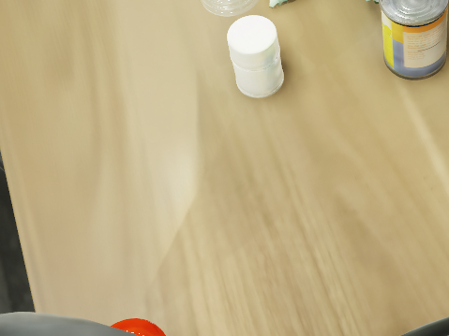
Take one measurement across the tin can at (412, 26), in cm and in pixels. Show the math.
Actual size ≈ 4.4 cm
Edge pixels: (382, 26), (447, 26)
Apparent size = 447 − 382 = 65 px
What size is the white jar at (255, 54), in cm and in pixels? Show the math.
Actual size ≈ 6.2 cm
Edge pixels: (247, 16), (264, 97)
Apparent size = √((264 − 247)² + (97 − 16)²) = 83 px
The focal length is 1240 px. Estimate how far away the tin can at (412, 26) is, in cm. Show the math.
Distance = focal length × actual size ÷ apparent size = 1240 × 4.4 ÷ 65 = 83.9 cm
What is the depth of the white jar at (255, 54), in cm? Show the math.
Distance = focal length × actual size ÷ apparent size = 1240 × 6.2 ÷ 83 = 92.6 cm
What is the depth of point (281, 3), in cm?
93.8
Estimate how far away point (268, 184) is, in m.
0.85
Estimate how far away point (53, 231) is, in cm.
84.1
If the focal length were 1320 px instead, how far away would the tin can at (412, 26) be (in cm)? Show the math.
Distance = focal length × actual size ÷ apparent size = 1320 × 4.4 ÷ 65 = 89.4 cm
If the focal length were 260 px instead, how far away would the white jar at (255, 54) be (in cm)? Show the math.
Distance = focal length × actual size ÷ apparent size = 260 × 6.2 ÷ 83 = 19.4 cm
